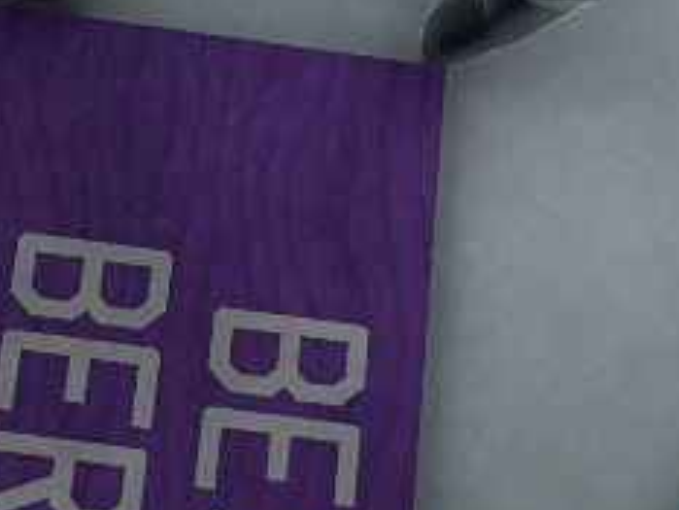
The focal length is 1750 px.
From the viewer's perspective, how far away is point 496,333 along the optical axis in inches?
10.62

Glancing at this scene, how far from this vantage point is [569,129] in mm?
286

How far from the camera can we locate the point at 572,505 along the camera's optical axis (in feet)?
0.854

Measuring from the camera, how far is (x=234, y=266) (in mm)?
260

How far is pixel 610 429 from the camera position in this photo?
266 mm

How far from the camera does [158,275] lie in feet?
0.844

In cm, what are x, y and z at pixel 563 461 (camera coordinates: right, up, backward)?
(3.3, -3.1, -26.3)

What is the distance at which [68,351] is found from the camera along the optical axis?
25.0cm

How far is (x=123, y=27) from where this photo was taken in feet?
0.896

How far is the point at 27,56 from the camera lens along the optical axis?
0.269m
